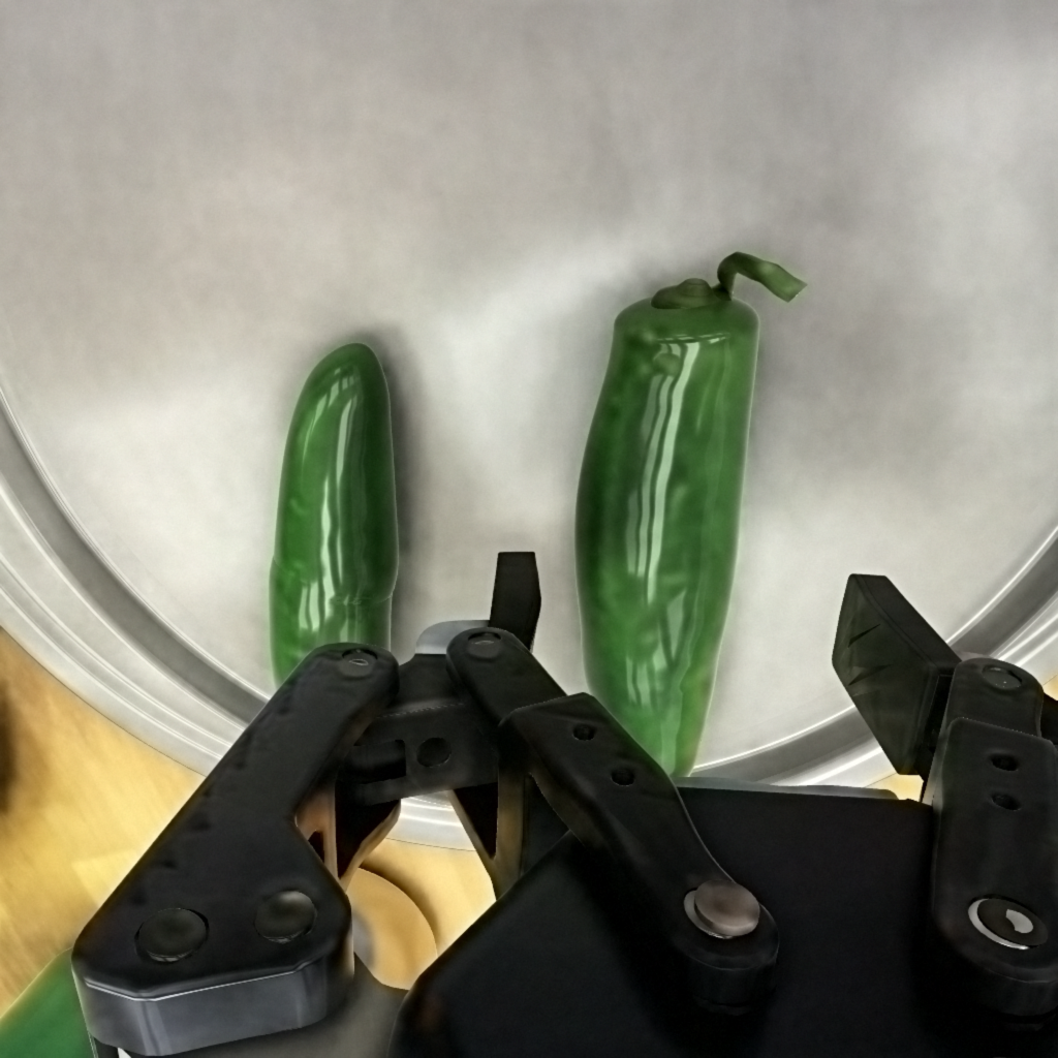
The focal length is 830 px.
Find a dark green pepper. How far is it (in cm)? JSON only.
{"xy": [315, 538], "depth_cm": 19.8}
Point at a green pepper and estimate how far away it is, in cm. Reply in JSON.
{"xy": [633, 484], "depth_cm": 18.2}
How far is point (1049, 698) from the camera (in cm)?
12.9
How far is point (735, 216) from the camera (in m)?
0.192
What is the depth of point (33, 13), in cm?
18.3
